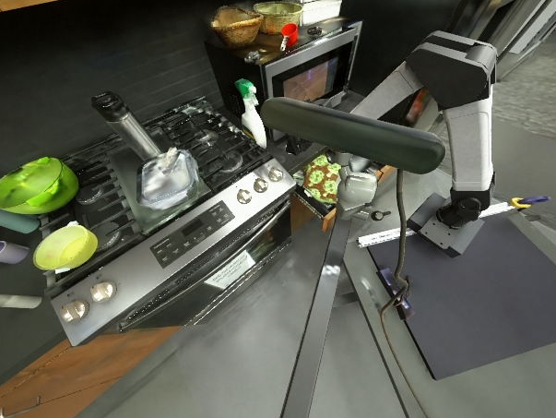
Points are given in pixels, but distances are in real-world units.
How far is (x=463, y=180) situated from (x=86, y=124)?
4.164 ft

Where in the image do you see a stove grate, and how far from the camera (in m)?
[54, 282], 0.501 m

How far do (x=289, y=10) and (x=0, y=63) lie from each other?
97.1 centimetres

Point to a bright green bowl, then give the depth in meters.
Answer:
[37,180], 0.641 meters

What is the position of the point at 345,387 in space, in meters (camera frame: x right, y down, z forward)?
(0.382, 0.997, 1.025)

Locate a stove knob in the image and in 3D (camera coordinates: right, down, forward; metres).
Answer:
(67, 311), at (-0.506, 0.247, 0.453)

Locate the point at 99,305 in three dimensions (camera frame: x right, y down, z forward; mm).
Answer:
(-470, 255, 493)

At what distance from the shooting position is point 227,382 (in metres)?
1.082

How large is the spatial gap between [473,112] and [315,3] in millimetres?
800

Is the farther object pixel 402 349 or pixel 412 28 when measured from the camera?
pixel 412 28

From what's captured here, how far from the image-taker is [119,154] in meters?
0.750

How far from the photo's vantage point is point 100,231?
60.6 cm

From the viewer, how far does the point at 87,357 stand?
72.5 cm

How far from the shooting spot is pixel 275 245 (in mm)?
1092

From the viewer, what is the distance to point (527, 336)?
410 millimetres

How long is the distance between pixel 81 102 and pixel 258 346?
58.55 inches

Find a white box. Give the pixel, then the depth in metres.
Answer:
(325, 7), 0.736 metres

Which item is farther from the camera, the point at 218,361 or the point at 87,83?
the point at 218,361

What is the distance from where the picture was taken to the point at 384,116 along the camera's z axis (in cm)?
97.2

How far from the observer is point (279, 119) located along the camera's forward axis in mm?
183

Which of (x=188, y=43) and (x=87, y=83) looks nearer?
(x=87, y=83)

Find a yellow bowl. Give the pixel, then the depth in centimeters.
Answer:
(65, 247), 53.4 centimeters

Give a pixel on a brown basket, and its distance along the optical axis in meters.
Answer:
(240, 23), 0.605 meters
